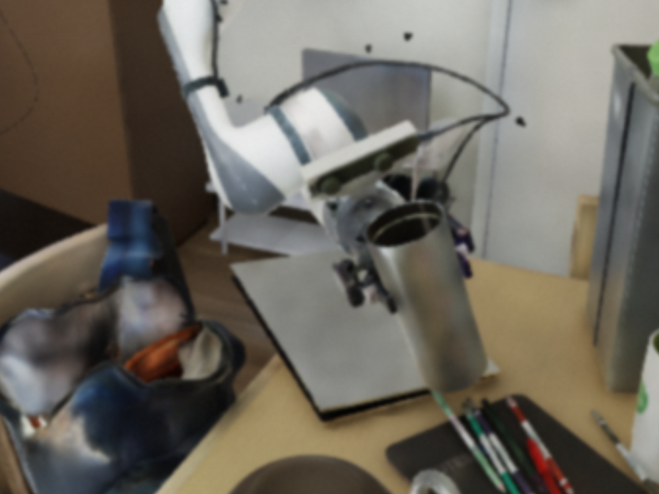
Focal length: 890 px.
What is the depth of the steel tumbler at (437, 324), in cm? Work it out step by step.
Actual size: about 20.2 cm
Edges: (397, 204), (460, 390)
Size in the image = sqrt((460 - 397)^2 + (390 - 204)^2) = 196 px
Depth = focal length * actual size / size in the image = 890 * 20.2 / 196 = 91.7 cm
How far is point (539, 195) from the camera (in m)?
2.720
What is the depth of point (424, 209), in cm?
88.1
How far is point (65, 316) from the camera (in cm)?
96.8
